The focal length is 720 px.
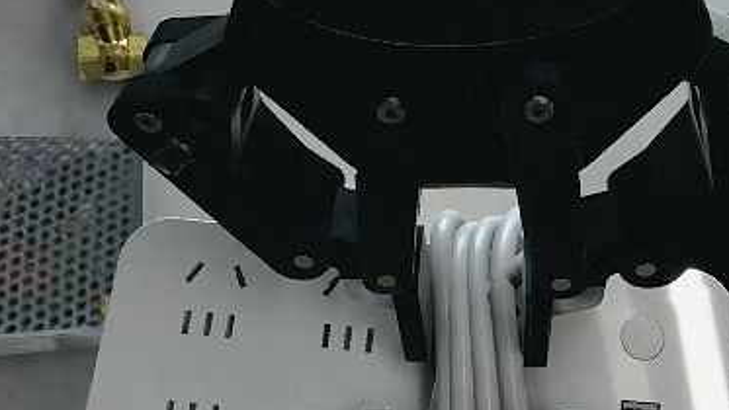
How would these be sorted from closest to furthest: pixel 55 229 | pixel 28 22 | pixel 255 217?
pixel 255 217 < pixel 55 229 < pixel 28 22

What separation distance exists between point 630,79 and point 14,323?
29.3 cm

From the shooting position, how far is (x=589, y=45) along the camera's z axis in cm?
11.6

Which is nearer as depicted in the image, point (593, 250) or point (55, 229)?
point (593, 250)

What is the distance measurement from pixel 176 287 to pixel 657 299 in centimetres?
14.4

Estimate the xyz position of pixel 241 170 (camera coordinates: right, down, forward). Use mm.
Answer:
(-25, -7, 154)

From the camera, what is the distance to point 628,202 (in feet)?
0.52

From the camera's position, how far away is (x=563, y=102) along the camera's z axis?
11.7 centimetres

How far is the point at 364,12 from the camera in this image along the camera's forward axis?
88mm

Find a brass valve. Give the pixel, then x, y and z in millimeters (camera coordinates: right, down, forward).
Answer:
[122, 51], at (-126, -82, 406)

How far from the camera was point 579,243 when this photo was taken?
0.492 feet

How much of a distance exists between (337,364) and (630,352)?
0.09 meters

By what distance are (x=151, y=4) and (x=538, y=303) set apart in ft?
1.15

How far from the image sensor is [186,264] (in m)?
0.23

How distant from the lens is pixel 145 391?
0.22 meters

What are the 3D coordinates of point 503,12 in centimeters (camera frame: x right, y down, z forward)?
(1.7, -2.3, 8.4)

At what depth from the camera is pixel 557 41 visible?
116mm

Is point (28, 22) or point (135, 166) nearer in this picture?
point (135, 166)

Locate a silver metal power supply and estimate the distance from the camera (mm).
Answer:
(4, 264), 337 mm
